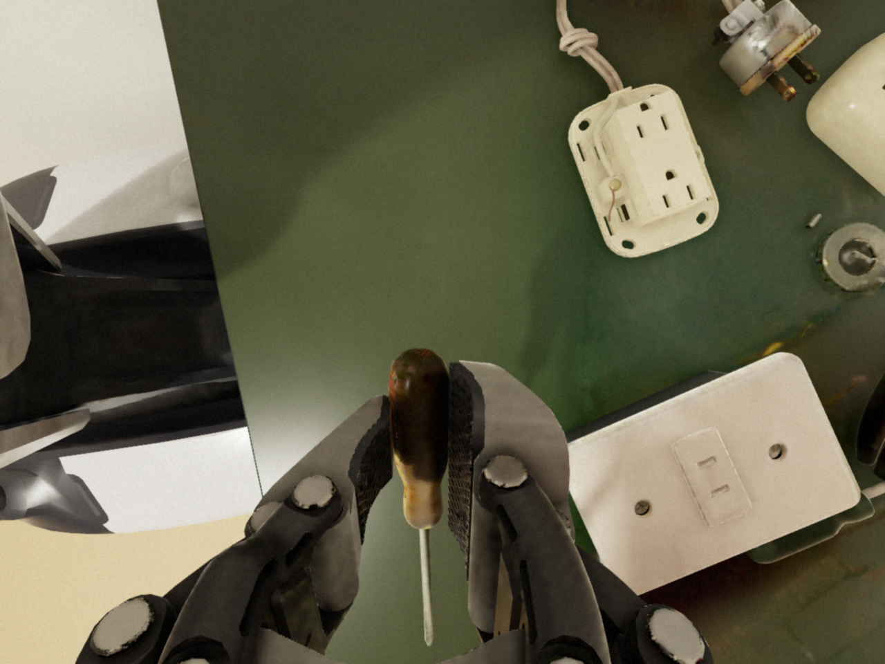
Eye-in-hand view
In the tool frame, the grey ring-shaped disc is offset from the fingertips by 21.7 centimeters to the right, 2.1 centimeters up and 10.6 centimeters forward.
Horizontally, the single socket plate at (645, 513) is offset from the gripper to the right.
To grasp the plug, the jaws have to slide right.
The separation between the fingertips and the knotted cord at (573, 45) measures 21.8 centimeters.
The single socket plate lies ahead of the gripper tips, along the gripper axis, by 1.7 centimeters.
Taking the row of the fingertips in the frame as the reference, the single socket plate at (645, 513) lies below it.
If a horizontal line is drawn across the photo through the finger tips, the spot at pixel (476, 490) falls below it.
